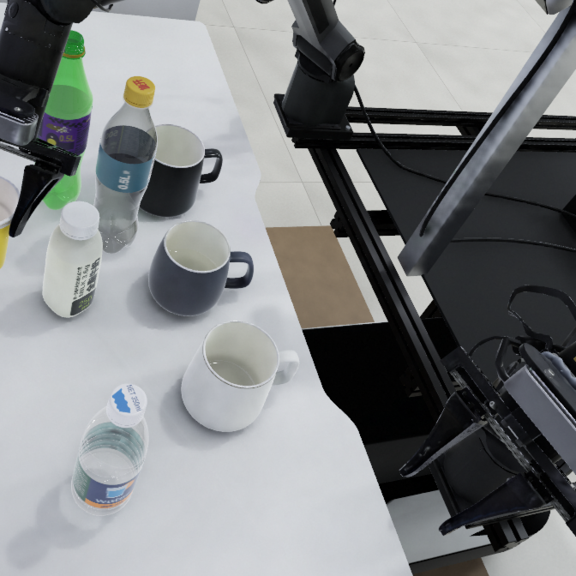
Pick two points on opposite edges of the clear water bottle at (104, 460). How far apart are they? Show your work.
Actual size ≈ 5.7 cm
Edge pixels: (77, 453), (140, 471)
Apparent size = √((140 − 77)² + (471 − 453)²) = 66 px
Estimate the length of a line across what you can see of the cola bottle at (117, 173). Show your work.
Actual size ≈ 6.0 cm
Edge pixels: (96, 169), (149, 181)
Apparent size = √((149 − 96)² + (181 − 169)²) = 54 px
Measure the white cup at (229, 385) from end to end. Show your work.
Actual size ≈ 11.8 cm
Edge pixels: (203, 425), (265, 332)
Apparent size = √((265 − 203)² + (425 − 332)²) = 112 px
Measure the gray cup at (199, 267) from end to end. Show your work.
Actual size ≈ 11.0 cm
Edge pixels: (166, 309), (225, 236)
Apparent size = √((225 − 166)² + (309 − 236)²) = 94 px
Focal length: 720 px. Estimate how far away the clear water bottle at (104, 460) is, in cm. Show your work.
Distance = focal length × actual size ÷ apparent size = 720 × 5.7 ÷ 66 = 62.2 cm
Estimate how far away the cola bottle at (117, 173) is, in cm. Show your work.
Distance = focal length × actual size ÷ apparent size = 720 × 6.0 ÷ 54 = 80.0 cm
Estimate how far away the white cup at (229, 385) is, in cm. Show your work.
Distance = focal length × actual size ÷ apparent size = 720 × 11.8 ÷ 112 = 75.9 cm
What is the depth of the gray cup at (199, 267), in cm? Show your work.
Distance = focal length × actual size ÷ apparent size = 720 × 11.0 ÷ 94 = 84.3 cm
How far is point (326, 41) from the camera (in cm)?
99.3
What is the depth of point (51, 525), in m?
0.669
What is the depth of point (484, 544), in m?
1.375
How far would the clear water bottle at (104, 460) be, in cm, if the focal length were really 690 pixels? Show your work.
Distance = focal length × actual size ÷ apparent size = 690 × 5.7 ÷ 66 = 59.6 cm
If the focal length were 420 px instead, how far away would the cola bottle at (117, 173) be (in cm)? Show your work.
Distance = focal length × actual size ÷ apparent size = 420 × 6.0 ÷ 54 = 46.7 cm
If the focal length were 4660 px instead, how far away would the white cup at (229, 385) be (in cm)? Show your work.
Distance = focal length × actual size ÷ apparent size = 4660 × 11.8 ÷ 112 = 491.0 cm
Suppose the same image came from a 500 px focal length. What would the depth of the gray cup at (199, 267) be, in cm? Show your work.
Distance = focal length × actual size ÷ apparent size = 500 × 11.0 ÷ 94 = 58.5 cm
